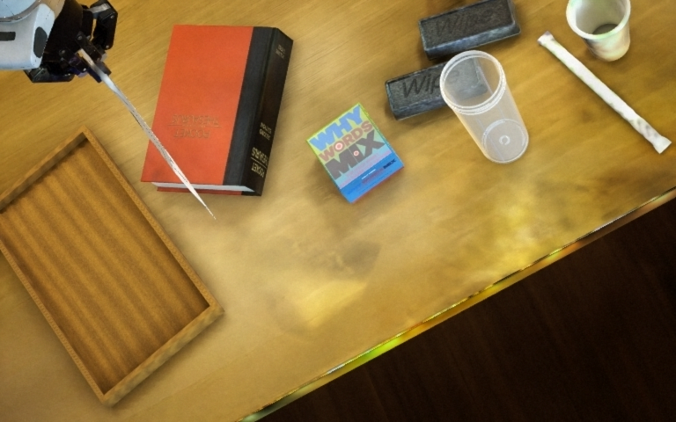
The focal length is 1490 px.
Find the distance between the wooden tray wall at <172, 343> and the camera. 1.96 m.
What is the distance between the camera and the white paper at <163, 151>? 1.78 m.
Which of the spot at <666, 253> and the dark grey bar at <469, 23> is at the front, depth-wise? The dark grey bar at <469, 23>.
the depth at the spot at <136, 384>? 1.98 m.
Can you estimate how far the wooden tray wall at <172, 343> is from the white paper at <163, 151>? 0.30 m.
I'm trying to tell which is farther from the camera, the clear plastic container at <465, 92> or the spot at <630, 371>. The spot at <630, 371>.
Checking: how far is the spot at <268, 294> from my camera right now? 1.97 m.
